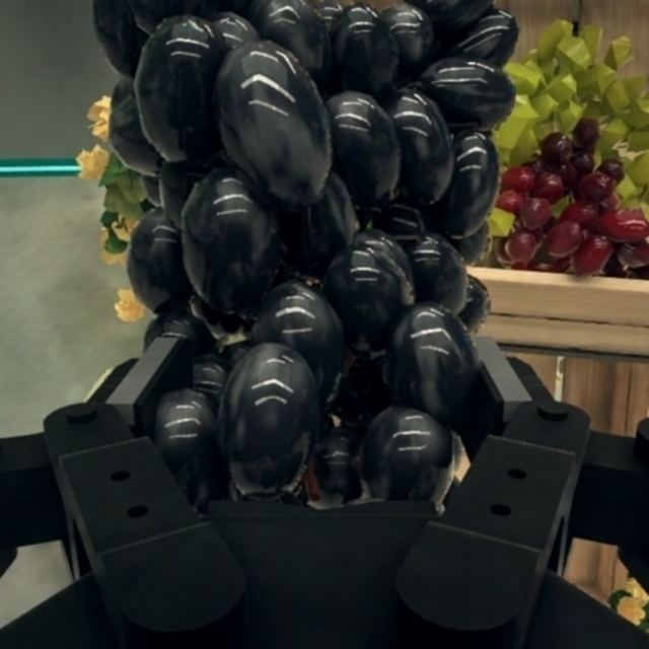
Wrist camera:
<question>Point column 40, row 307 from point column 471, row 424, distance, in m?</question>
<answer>1.879 m.</answer>
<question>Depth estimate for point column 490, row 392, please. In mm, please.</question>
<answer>132 mm.</answer>
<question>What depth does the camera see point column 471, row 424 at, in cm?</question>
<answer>14.7 cm.</answer>
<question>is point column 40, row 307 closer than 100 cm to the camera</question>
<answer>No.</answer>
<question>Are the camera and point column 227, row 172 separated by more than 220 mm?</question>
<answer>No.</answer>
